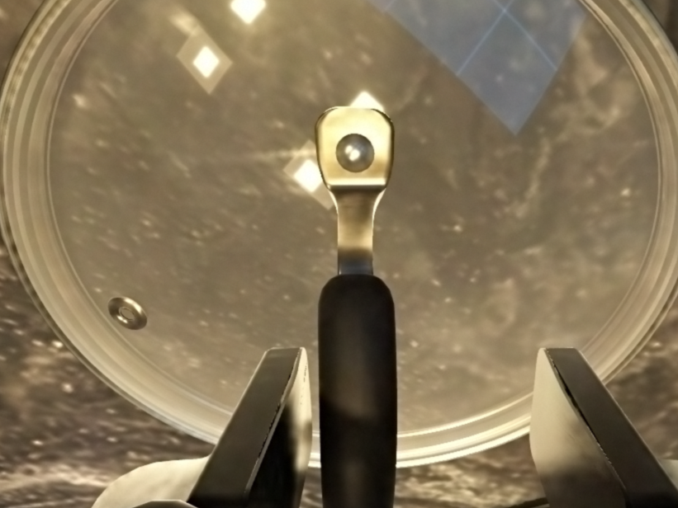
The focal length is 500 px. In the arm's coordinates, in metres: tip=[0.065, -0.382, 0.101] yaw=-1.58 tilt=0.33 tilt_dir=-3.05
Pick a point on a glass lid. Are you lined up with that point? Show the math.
Glass lid: at (259, 64)
Spot straight below the gripper: (411, 301)
Gap right in the picture ≈ -0.026 m
Gap up in the picture ≈ 0.050 m
Picture right, in the arm's axes = (cos(yaw), sin(yaw)) = (cos(-1.58), sin(-1.58)) = (-0.009, -1.000)
Picture up, in the arm's axes = (-sin(yaw), cos(yaw)) = (1.000, -0.009)
Move = gap right × picture right + gap up × picture up = -0.026 × (-0.009, -1.000) + 0.050 × (1.000, -0.009) = (0.050, 0.026) m
Target = tip + move = (0.065, -0.382) + (0.050, 0.026) = (0.115, -0.356) m
Distance to move = √(0.050² + 0.026²) = 0.056 m
Lined up (within 0.02 m)? 0.056 ≥ 0.02, so no
